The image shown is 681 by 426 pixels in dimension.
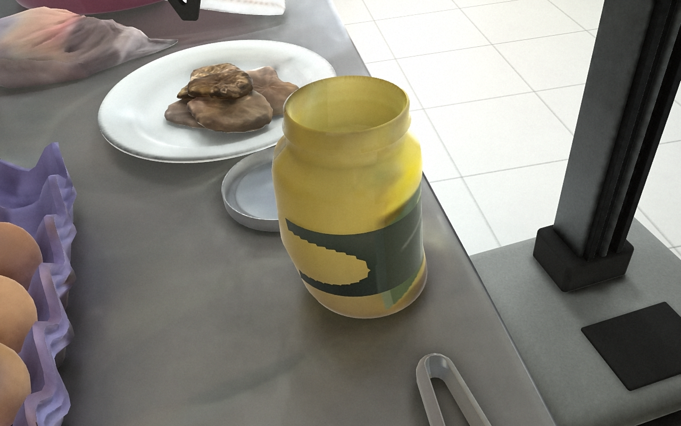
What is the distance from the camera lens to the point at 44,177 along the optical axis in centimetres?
45.2

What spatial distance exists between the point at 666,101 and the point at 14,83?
964 millimetres

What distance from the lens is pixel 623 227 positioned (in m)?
1.133

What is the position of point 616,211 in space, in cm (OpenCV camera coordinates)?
(53.2, -0.3, 109.4)

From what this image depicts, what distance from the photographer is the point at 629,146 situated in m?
1.011

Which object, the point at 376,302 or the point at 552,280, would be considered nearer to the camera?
the point at 376,302

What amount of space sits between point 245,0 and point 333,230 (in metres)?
0.509

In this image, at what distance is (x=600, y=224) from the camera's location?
3.614 ft

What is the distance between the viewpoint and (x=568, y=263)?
1172 mm

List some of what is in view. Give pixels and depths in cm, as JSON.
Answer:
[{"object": "plastic bag", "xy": [57, 33], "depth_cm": 63.3}]

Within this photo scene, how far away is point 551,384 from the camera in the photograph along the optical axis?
3.491 feet

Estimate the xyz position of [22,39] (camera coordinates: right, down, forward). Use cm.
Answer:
(-35.0, -19.1, 62.5)

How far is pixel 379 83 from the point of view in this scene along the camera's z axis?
0.319m

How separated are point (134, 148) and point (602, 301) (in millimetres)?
1038

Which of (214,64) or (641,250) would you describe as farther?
(641,250)

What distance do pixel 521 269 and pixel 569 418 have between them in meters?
0.356

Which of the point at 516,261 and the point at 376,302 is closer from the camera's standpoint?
the point at 376,302

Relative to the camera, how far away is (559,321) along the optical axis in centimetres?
116.3
